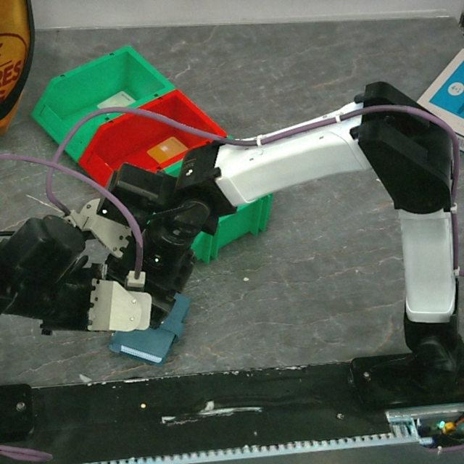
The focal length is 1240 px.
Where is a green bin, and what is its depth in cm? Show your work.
Location: (133, 79)
Edges: (36, 121), (151, 65)
Size in pixels = √((151 - 36)² + (121 - 65)²) = 128 px
Physical size ≈ 19.2 cm
Distance from the camera = focal length · physical size / size in pixels = 1240 · 19.2 / 128 = 186.0 cm
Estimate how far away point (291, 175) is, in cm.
135.3
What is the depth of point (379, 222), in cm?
181.1
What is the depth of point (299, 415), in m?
1.572
